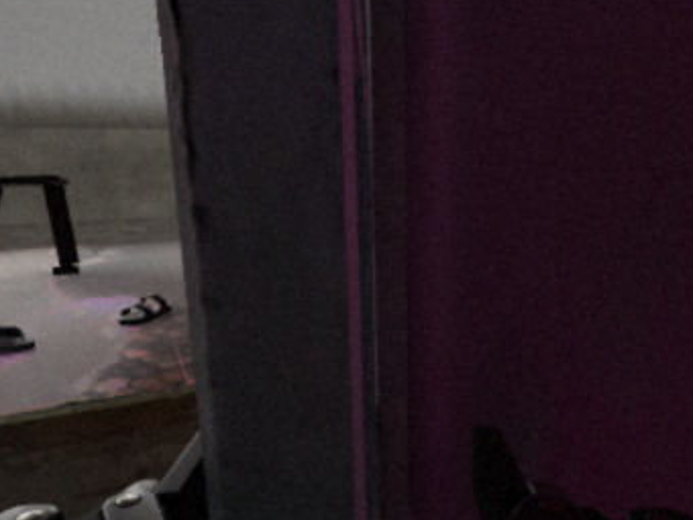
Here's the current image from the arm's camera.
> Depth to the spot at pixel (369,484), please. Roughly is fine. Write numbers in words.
seventeen inches
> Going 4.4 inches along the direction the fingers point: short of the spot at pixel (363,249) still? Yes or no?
yes
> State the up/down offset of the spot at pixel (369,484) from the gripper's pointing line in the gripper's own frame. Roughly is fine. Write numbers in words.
down six inches
